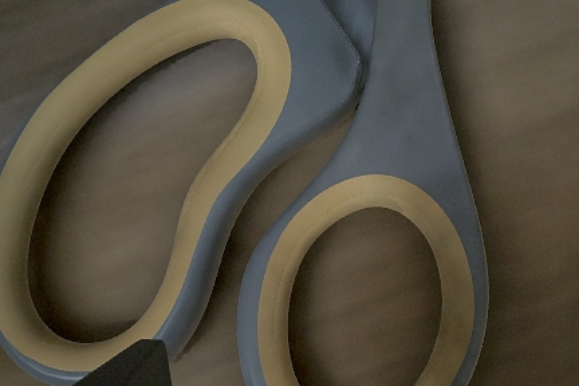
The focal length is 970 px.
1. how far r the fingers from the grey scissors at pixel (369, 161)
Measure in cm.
5.3 centimetres.
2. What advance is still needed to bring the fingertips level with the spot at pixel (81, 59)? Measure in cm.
7.5 centimetres.
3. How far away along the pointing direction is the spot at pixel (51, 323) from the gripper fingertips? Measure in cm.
4.5 centimetres.
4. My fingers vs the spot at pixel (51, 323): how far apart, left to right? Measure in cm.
Left 6.2 centimetres.
